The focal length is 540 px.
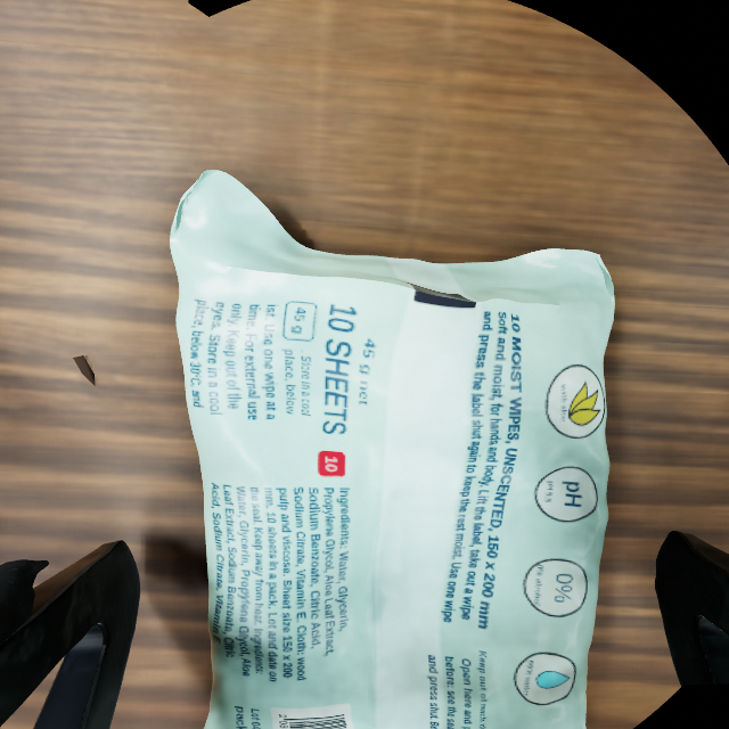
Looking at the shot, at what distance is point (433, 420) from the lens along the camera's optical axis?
89 mm

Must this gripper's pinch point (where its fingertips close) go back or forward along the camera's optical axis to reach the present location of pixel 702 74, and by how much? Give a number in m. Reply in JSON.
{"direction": "back", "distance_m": 0.093}

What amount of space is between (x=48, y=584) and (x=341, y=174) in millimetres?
86

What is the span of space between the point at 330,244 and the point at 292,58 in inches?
1.33

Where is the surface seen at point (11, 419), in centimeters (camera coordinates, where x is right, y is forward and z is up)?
(-7.0, 10.7, -1.1)

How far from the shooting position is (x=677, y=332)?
11.2 cm

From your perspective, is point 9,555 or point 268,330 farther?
point 9,555

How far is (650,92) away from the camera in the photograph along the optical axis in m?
0.103

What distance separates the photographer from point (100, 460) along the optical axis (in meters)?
0.110

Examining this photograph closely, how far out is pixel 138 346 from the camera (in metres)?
0.106

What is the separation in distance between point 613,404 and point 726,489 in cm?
3.4

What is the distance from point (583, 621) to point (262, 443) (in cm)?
6.7

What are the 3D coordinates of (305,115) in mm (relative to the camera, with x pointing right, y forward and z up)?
(-11, 100, 46)

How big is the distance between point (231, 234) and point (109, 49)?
0.042 meters

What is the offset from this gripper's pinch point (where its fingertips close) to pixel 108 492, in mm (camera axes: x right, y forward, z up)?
(-58, 4, 13)

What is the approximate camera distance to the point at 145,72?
0.097 m

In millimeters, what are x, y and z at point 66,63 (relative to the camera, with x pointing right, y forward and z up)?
(-53, 96, 54)

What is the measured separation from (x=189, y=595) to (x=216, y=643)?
25 mm

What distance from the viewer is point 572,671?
0.100m

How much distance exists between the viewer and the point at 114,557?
0.100m

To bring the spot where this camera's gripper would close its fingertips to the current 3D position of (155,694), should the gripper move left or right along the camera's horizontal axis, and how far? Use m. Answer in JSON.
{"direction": "left", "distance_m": 0.052}

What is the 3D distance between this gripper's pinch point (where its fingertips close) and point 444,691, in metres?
0.024

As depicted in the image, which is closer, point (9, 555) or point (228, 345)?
point (228, 345)

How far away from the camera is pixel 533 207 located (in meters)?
0.106
